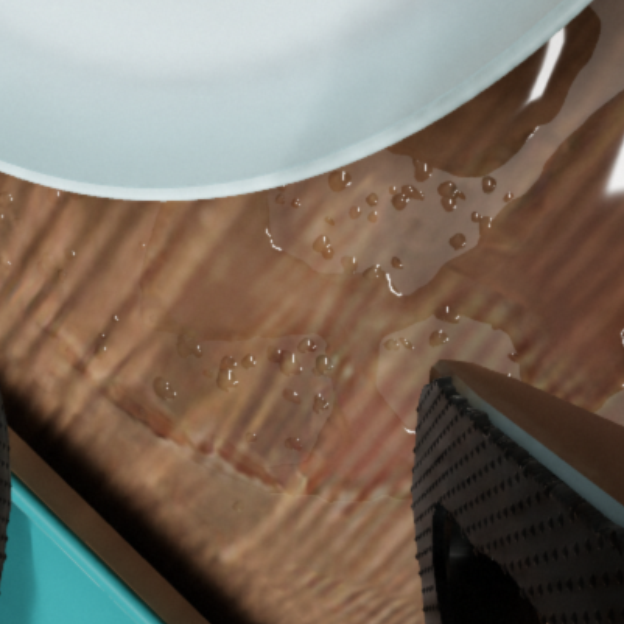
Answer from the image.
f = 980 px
**which one closer to camera, the spot at [601, 254] or the spot at [333, 559]?**
the spot at [601, 254]

**What is the distance between the camera and the spot at [287, 243] (meters)?**
0.170 meters

**Find out if the spot at [520, 262] is farther than 0.07 meters from the camera
Reply YES or NO.**
YES

**For this image, determine the depth of the spot at [602, 221]. Answer in meters.**
0.146 meters

**Tell me how far into the scene the spot at [534, 329] sits, measured from the camera. Answer in meters.**
0.157 meters

